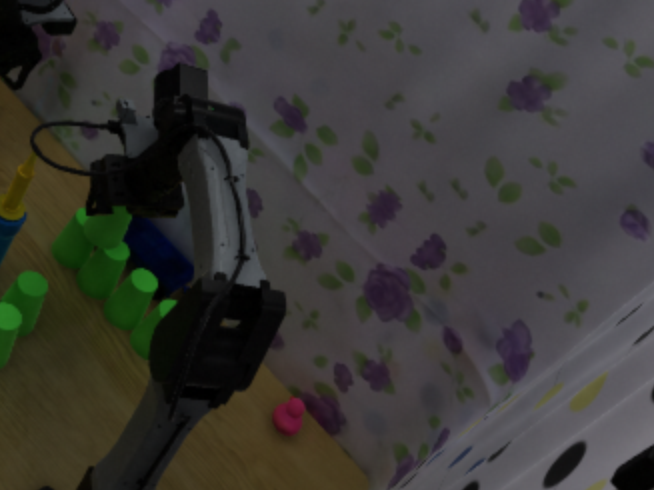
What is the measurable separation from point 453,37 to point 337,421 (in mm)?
615

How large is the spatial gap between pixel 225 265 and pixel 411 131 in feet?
1.450

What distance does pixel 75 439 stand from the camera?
1.237 meters

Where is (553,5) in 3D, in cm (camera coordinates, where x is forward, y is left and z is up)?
(108.8, -25.0, 26.8)

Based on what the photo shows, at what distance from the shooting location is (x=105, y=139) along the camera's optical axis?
4.991ft

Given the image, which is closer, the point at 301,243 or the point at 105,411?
the point at 105,411

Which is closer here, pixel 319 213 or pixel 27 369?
pixel 27 369

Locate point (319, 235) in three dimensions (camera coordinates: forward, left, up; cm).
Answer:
(138.4, 1.2, 1.5)

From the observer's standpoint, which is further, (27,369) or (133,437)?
(27,369)

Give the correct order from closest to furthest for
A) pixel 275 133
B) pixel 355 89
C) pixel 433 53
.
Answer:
pixel 433 53, pixel 355 89, pixel 275 133

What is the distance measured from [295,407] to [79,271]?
0.382 metres

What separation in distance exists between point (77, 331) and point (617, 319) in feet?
2.402

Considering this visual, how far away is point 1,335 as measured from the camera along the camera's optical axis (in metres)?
1.185

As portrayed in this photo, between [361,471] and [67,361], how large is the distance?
480 mm

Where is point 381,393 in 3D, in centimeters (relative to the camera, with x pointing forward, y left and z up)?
(142.1, -7.7, -21.6)

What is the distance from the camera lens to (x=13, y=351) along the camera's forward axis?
126.7 centimetres

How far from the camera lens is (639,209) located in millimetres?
1131

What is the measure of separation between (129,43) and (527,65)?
61.8 centimetres

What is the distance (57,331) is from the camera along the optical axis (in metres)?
1.327

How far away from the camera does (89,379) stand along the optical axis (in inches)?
51.45

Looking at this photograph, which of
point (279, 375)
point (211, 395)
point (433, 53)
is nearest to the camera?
point (211, 395)

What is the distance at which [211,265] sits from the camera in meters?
0.897

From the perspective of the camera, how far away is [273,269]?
1444 mm
